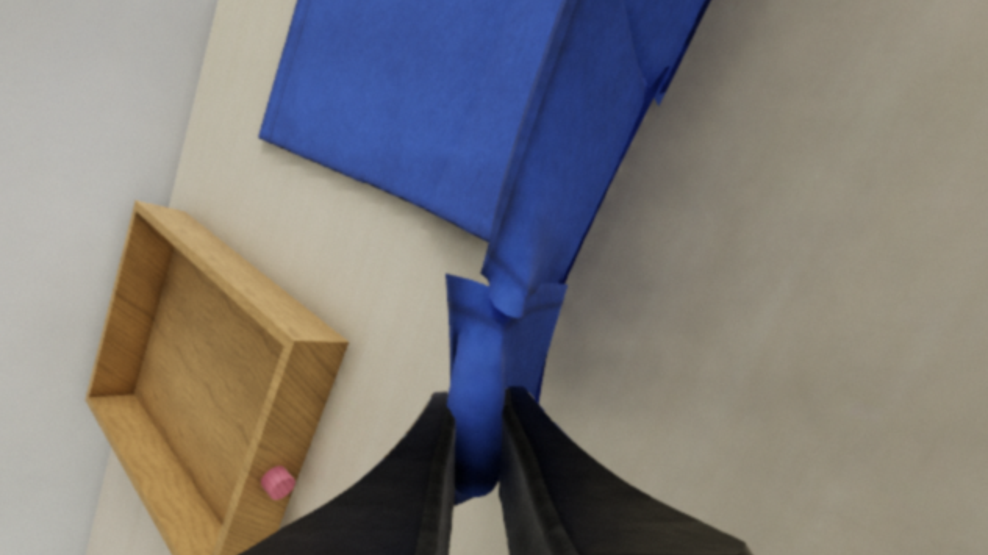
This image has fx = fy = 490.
Is the box @ (214, 352) positioned less than 90 centimeters from the arm's fingertips? Answer yes or no. yes
